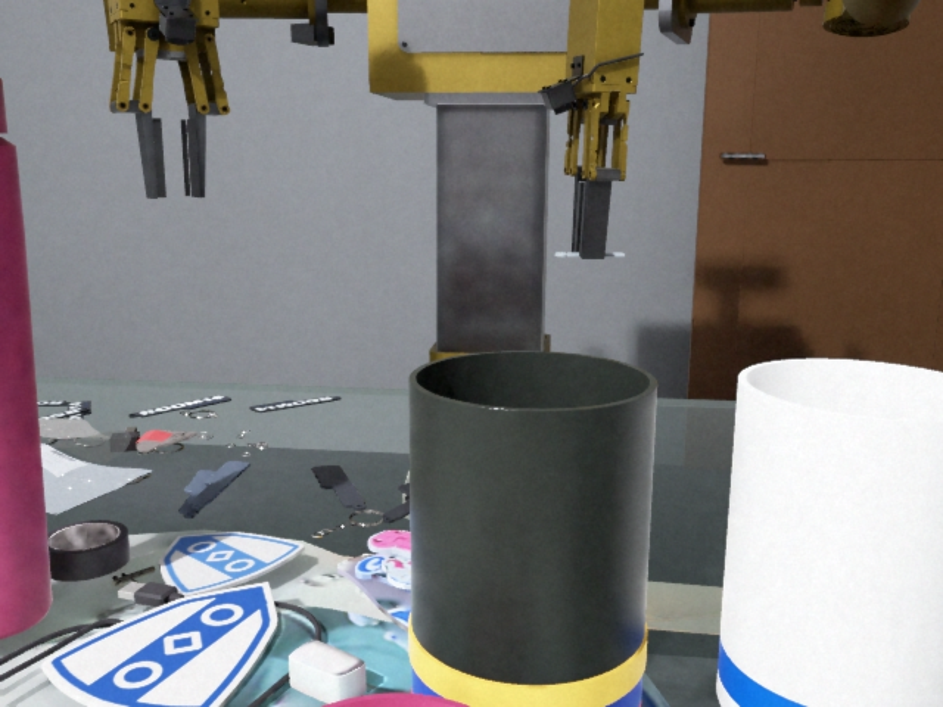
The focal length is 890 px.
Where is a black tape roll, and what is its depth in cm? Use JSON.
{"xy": [97, 550], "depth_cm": 52.2}
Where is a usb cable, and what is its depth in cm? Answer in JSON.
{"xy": [131, 591], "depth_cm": 49.6}
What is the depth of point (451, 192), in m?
1.157
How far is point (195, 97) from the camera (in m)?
0.775
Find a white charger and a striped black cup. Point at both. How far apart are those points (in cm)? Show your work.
White charger: pixel (333, 669), depth ≈ 40.0 cm
Striped black cup: pixel (572, 557), depth ≈ 33.7 cm
Difference across the image ≈ 11.9 cm
Depth difference = 40.0 − 33.7 = 6.3 cm
Total distance = √(difference across the image² + depth difference²) = √(11.9² + 6.3²) = 13.5 cm
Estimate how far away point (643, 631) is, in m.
0.377
